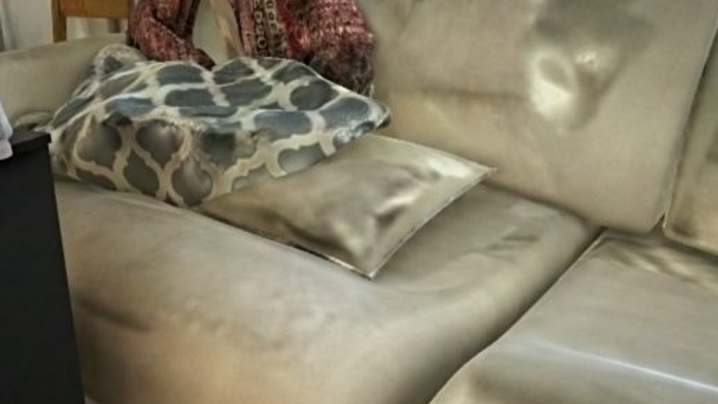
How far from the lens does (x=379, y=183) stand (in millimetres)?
1021

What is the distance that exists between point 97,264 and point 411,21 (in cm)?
67.3

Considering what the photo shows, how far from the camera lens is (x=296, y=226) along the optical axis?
96.4 cm

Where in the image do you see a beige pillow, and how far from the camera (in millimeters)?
[381,196], 1000 millimeters

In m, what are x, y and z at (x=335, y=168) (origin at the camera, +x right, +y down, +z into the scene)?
(-0.035, -0.048, 1.043)

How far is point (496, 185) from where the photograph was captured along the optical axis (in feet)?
4.113

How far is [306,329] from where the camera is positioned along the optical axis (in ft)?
2.511

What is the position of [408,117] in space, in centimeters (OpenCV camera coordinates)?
(8.5, -14.7, 127.1)

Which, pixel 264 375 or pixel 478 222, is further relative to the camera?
pixel 478 222

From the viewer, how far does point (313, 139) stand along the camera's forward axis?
1.048 m

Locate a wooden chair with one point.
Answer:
(93, 2)

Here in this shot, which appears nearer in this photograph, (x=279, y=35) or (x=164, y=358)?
(x=164, y=358)

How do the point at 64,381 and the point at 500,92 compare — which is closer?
the point at 64,381

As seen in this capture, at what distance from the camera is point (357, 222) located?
0.952 metres

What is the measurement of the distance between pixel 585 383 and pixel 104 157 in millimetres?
748

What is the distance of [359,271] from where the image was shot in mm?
897

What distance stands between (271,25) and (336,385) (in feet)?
2.563

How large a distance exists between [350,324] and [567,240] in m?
0.503

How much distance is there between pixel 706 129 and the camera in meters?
1.097
